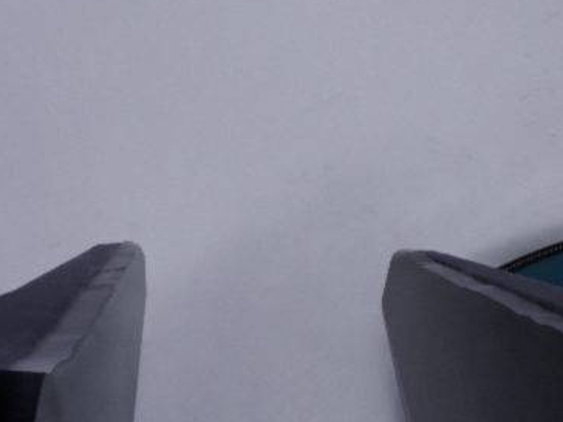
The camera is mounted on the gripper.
Who is nearer to the camera, point (102, 271) or point (48, 314)?
Point (48, 314) is in front.
From the viewpoint of this shot, is point (457, 286) under 7.5 cm away? Answer yes or no.
no
What's the z-distance of point (10, 317) from the camera?
I'd say 7.1 cm.
What distance separates point (87, 334) from the camera?
It's roughly 6.9 cm from the lens.
How much distance separates the camera from point (113, 359)?
8.8 cm or so.
